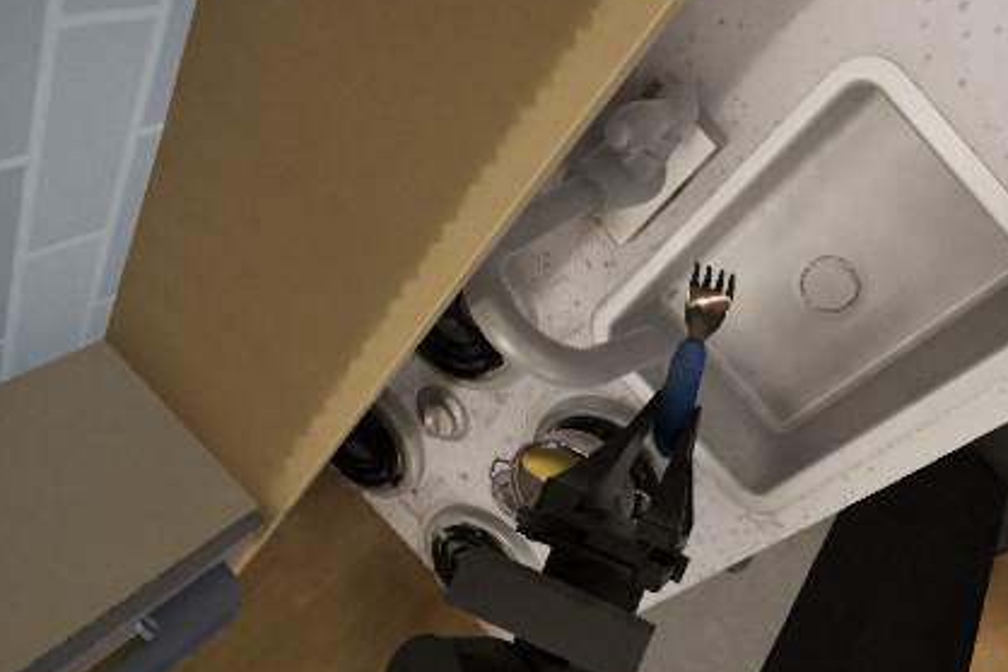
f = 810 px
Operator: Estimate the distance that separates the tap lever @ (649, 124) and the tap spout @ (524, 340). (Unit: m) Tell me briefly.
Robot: roughly 0.125 m
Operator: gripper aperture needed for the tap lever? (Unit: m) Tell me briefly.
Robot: About 0.022 m.
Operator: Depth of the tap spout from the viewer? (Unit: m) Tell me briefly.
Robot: I'd estimate 0.341 m.
